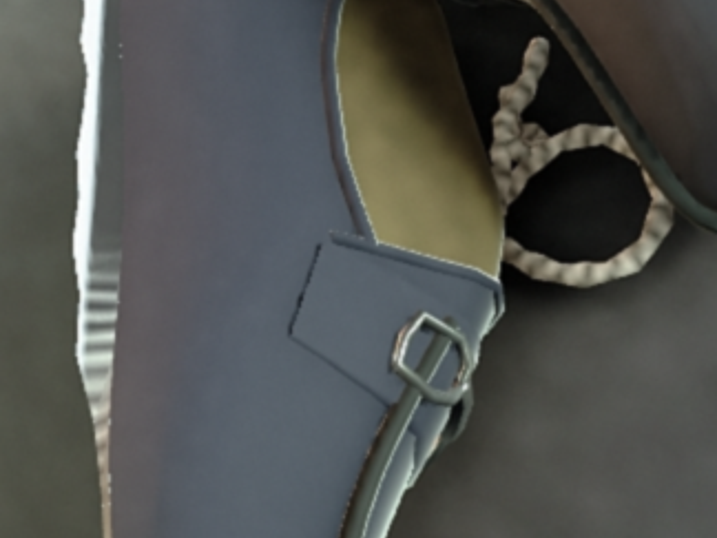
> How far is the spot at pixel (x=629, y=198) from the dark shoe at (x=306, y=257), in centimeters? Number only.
8.9
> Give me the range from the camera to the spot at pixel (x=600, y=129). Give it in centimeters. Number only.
25.4
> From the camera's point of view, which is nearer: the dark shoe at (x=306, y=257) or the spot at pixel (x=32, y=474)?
dark shoe at (x=306, y=257)
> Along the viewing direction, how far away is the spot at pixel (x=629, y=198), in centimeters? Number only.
26.0
